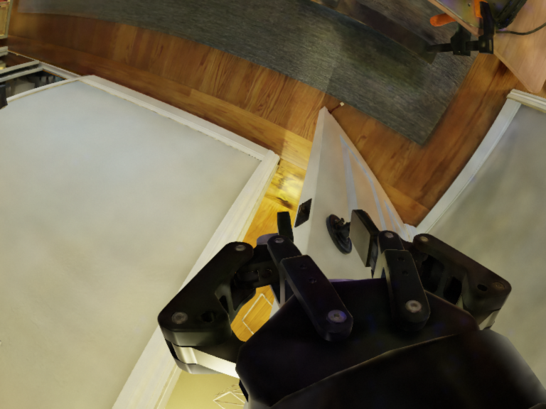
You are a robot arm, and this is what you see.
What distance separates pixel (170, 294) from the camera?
approx. 515 mm

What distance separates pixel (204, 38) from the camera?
approx. 1032 mm

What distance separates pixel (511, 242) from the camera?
approx. 638 mm

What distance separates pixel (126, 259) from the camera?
approx. 526 mm

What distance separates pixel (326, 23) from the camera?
approx. 902 mm

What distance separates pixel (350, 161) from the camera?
approx. 799 mm

